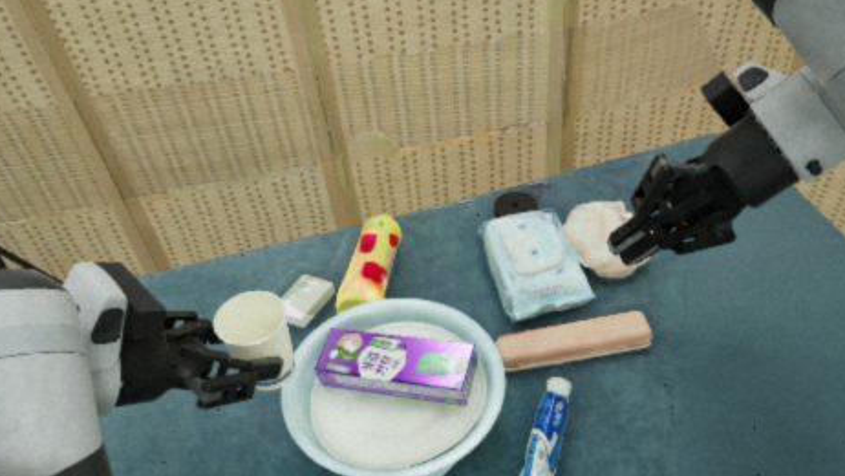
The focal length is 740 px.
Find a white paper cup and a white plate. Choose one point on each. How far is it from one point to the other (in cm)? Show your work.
White paper cup: at (249, 335), depth ≈ 78.3 cm
White plate: at (374, 420), depth ≈ 83.7 cm
Offset across the image ≈ 16.2 cm
Depth offset = 83.7 − 78.3 = 5.4 cm
Straight-line distance = √(offset across the image² + depth offset²) = √(16.2² + 5.4²) = 17.1 cm
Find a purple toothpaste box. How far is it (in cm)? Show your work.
Location: (419, 372)
Edge pixels: (320, 356), (473, 375)
Span in pixels = √((473 − 320)² + (375 − 356)²) = 154 px
True span ≈ 17.9 cm
Distance from the camera = focal length × true span / span in pixels = 740 × 17.9 / 154 = 86.0 cm
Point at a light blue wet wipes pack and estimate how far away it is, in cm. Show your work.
Location: (522, 281)
Edge pixels: (492, 277), (572, 249)
Span in pixels = √((572 − 492)² + (277 − 249)²) = 85 px
True span ≈ 11.8 cm
Distance from the camera = focal length × true span / span in pixels = 740 × 11.8 / 85 = 102.7 cm
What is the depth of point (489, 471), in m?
0.849
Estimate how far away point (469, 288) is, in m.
1.051
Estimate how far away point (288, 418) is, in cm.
81.2
